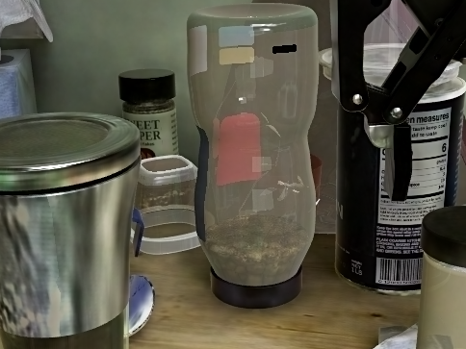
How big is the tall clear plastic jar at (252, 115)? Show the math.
Actual span ≈ 18.3 cm
Edge pixels: (252, 3), (252, 285)
Span in pixels = 285 - 3 = 282 px
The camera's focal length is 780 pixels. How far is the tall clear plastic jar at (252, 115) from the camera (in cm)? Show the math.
Distance from the camera = focal length × actual span / span in pixels = 780 × 18.3 / 282 = 50.6 cm
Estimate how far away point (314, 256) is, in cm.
60.2
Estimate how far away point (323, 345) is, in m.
0.482
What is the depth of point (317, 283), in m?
0.560
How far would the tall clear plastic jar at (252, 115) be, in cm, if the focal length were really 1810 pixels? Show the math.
Distance from the camera = focal length × actual span / span in pixels = 1810 × 18.3 / 282 = 117.5 cm
